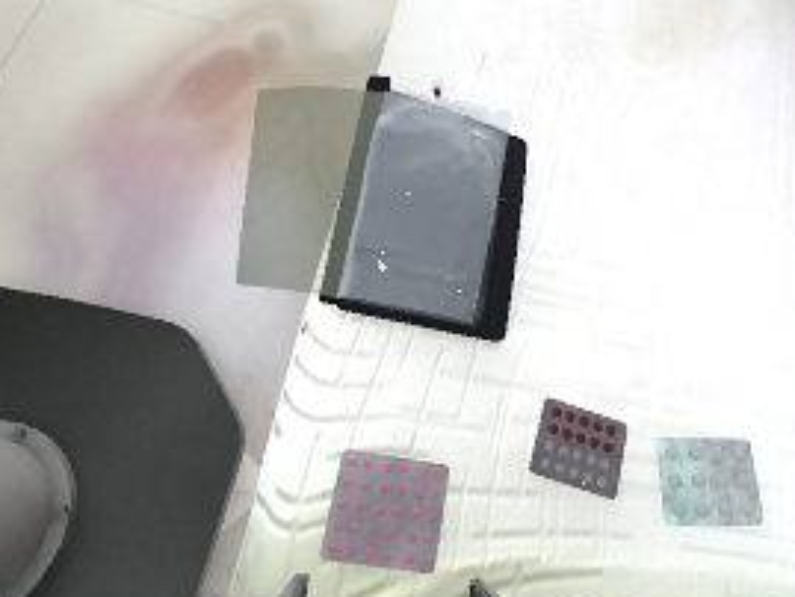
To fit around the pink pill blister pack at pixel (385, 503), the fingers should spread 6.9 centimeters.
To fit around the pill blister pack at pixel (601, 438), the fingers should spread 6.4 centimeters.
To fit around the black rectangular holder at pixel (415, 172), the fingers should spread 21.6 centimeters.
